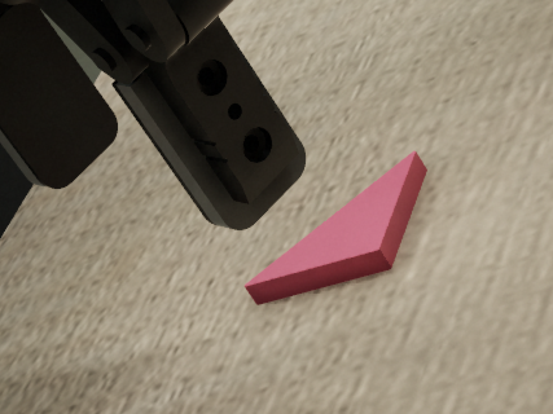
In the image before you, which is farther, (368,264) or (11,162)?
(11,162)

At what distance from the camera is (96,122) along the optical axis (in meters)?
0.474

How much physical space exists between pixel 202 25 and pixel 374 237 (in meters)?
0.121

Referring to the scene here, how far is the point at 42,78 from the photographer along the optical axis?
466 millimetres

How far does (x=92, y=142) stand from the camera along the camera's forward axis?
1.557ft

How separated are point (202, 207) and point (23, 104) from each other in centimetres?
6.6

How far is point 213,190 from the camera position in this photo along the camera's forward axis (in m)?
0.411

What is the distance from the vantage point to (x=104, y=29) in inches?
15.27

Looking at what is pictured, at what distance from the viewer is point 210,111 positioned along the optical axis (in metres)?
0.400

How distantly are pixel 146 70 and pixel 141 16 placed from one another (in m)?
0.029

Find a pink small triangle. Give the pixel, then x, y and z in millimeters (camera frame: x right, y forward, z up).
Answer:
(321, 254), at (10, 493, -10)

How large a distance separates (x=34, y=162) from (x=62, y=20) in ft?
0.253

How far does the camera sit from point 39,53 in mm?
465

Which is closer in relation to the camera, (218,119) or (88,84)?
(218,119)

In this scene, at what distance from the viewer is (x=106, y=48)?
39.0cm

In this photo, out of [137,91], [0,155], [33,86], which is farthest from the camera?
[0,155]

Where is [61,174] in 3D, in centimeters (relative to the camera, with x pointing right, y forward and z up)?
(-4.5, 47.1, 0.7)

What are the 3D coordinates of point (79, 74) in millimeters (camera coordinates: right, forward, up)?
(-41, 471, 28)
